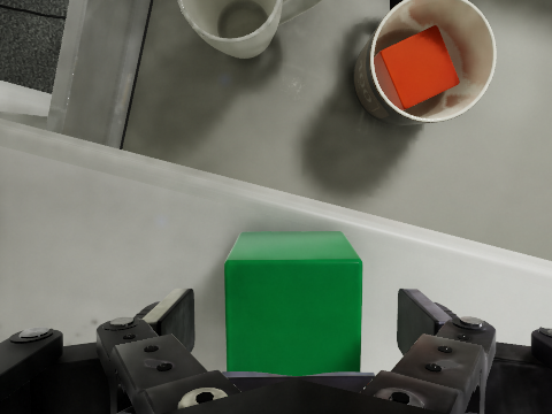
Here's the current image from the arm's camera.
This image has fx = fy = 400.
What's the left-right, up-down, front-back correction to get the jaws on the point at (383, 60)?
a) 2.7 in right, 5.7 in down, 6.4 in forward
b) 2.7 in left, 5.7 in down, 6.4 in forward
c) 2.7 in right, 5.7 in up, 6.4 in forward
d) 2.7 in left, 5.7 in up, 6.4 in forward
c) 2.7 in right, 5.7 in up, 6.4 in forward
What's the planar correction from the current tool axis to the point at (15, 207)?
a) 5.1 in right, 1.5 in up
b) 5.1 in left, 1.5 in up
c) 5.1 in left, 1.5 in down
d) 5.1 in right, 1.5 in down
b) 5.1 in left, 1.5 in up
What is the depth value of the point at (15, 207)?
a) 10.8 in
b) 7.3 in
b) 7.3 in
